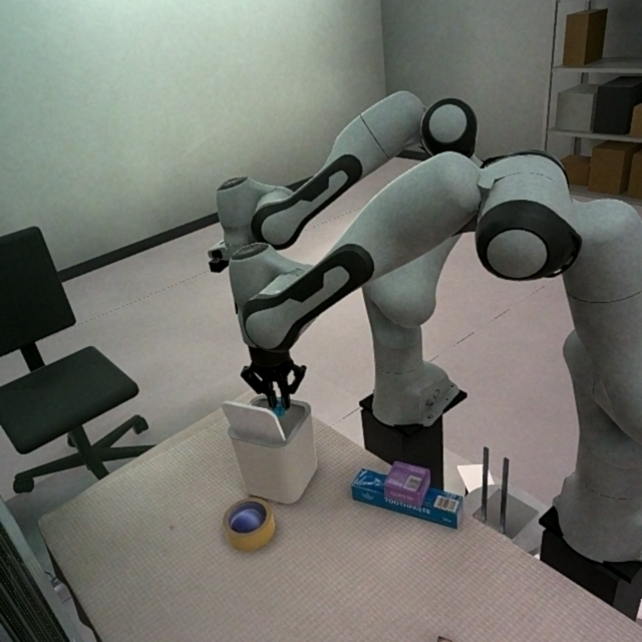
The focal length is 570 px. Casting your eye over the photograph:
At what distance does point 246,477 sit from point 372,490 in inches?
10.26

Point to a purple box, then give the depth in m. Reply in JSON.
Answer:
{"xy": [416, 479], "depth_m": 1.078}

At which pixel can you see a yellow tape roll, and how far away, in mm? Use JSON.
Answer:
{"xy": [257, 536], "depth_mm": 1066}

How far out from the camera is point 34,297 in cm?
216.7

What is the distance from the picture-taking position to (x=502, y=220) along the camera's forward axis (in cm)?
65.5

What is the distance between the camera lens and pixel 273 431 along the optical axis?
107.8cm

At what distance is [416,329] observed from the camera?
124.6 cm

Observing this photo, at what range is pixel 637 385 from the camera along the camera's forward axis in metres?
0.76

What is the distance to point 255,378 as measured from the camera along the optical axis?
1122 mm

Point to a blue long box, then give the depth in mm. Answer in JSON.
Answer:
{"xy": [440, 508], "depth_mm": 1059}

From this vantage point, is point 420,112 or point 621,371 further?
point 420,112

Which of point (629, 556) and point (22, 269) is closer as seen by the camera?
point (629, 556)

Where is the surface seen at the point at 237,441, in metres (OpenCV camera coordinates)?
(-0.165, 0.238, 1.116)

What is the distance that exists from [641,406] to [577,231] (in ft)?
0.87

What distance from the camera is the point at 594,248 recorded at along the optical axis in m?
0.69

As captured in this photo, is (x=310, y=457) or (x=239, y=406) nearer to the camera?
(x=239, y=406)

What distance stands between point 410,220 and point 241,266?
1.070ft

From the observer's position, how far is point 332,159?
1.13 meters

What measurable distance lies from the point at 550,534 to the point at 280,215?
0.79 metres

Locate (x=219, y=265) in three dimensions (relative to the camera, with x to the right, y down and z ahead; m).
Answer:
(-0.233, -0.127, 1.299)

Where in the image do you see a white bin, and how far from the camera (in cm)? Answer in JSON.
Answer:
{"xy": [261, 457], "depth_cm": 111.1}
